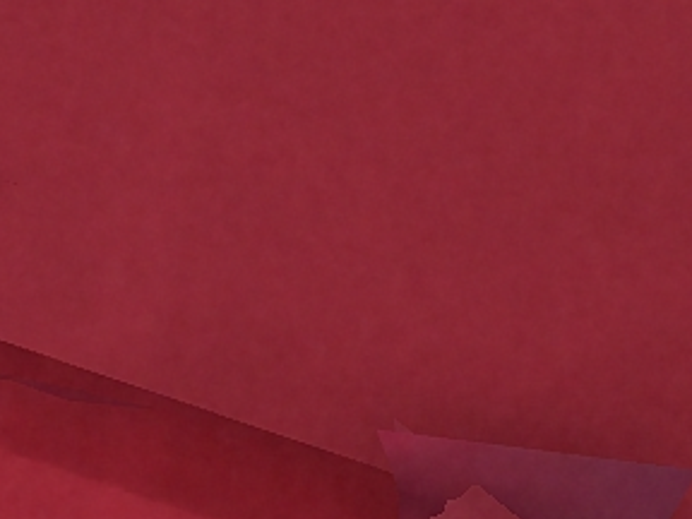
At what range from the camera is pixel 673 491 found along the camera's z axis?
4.04 inches

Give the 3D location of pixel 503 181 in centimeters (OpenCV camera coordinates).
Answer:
(1.1, -0.6, 12.1)

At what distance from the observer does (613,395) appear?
119 millimetres

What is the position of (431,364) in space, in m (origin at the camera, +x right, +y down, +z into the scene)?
(0.006, 0.007, 0.120)

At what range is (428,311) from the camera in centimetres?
12.1

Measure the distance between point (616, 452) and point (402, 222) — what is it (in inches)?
0.88

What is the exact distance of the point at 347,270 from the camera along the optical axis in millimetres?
121

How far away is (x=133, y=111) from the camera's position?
4.84 inches

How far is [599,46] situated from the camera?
0.400 feet

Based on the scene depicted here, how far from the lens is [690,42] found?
0.400 feet

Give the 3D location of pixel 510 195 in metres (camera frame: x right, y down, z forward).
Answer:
(0.012, -0.005, 0.121)

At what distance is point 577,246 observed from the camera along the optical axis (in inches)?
4.75

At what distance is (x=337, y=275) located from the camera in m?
0.121
